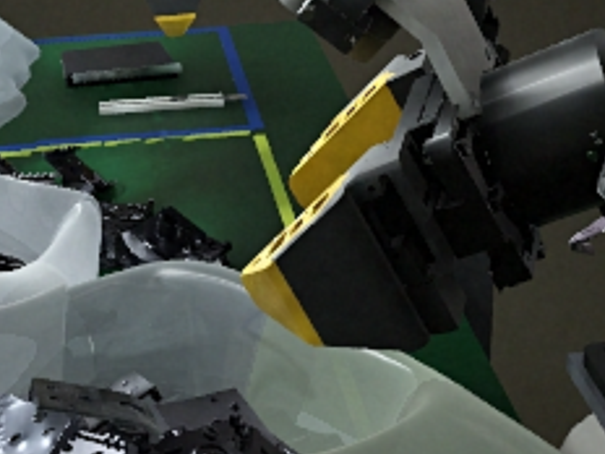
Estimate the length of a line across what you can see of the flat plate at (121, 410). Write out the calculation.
Real size: about 5.5 cm
Edge pixels: (28, 397), (156, 420)
Size in pixels = sqrt((156 - 28)^2 + (420 - 397)^2) = 130 px
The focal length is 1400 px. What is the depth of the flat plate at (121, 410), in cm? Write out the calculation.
Distance = focal length * real size / size in pixels = 1400 * 5.5 / 130 = 59.2 cm
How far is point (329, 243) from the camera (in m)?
0.464
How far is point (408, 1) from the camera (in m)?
0.474
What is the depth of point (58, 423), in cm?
58.7
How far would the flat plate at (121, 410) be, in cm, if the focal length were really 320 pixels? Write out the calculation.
Distance = focal length * real size / size in pixels = 320 * 5.5 / 130 = 13.5 cm
